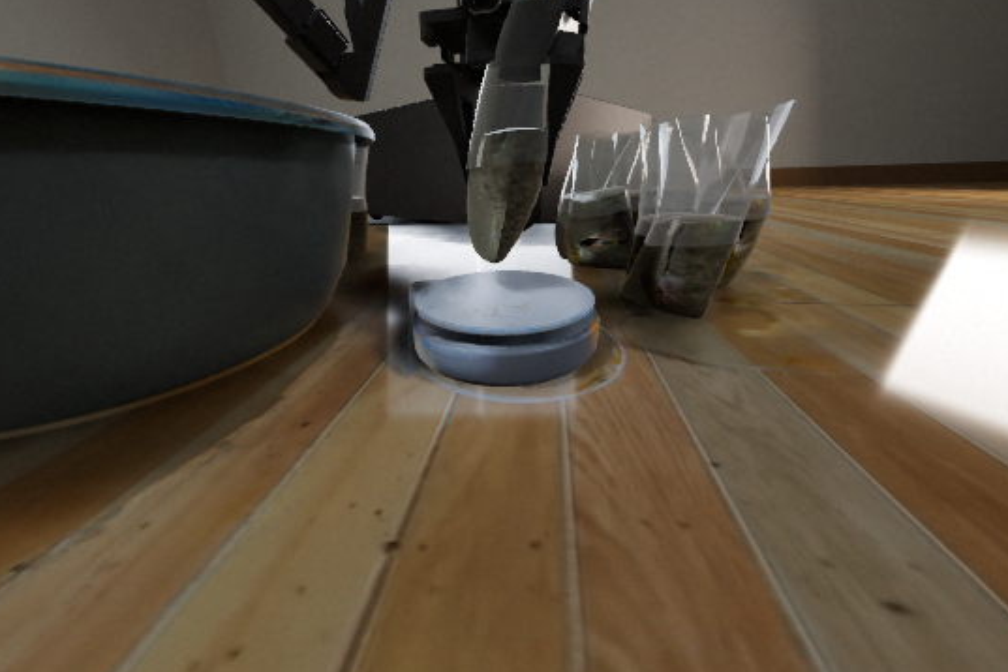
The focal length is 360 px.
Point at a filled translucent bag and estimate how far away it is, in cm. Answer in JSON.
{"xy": [517, 81], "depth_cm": 21.0}
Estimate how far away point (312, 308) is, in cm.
29.6
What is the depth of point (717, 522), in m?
0.138
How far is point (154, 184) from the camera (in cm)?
16.5
